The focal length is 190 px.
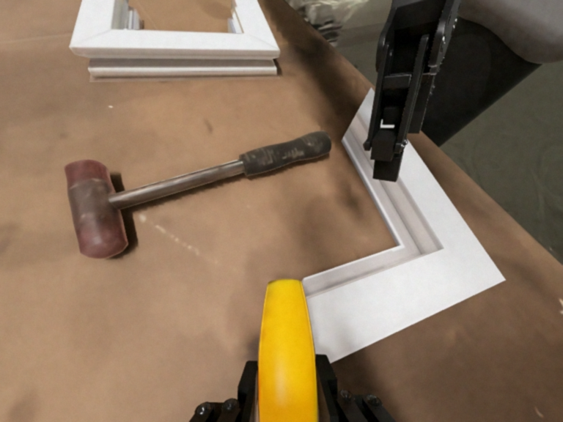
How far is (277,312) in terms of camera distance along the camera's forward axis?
0.371 feet

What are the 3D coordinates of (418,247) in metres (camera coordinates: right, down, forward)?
(0.149, 0.040, 0.211)

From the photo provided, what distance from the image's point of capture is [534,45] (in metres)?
0.206

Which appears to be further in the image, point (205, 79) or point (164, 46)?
point (205, 79)

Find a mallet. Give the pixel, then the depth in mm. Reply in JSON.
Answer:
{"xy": [92, 232], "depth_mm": 153}

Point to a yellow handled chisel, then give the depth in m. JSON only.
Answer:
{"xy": [287, 390], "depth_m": 0.090}

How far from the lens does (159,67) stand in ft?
0.864

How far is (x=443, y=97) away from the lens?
0.296 meters

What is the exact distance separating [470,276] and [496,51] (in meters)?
0.278

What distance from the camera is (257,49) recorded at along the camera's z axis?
0.894 feet

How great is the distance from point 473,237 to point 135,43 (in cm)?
44.5

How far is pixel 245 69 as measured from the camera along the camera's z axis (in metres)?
0.291

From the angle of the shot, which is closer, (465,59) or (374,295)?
(374,295)

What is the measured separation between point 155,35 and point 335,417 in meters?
0.401

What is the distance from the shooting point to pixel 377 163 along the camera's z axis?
0.418 ft

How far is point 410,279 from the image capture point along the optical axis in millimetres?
166

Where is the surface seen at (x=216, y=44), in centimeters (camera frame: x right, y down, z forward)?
(-8.9, -22.8, 26.4)

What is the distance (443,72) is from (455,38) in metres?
0.037
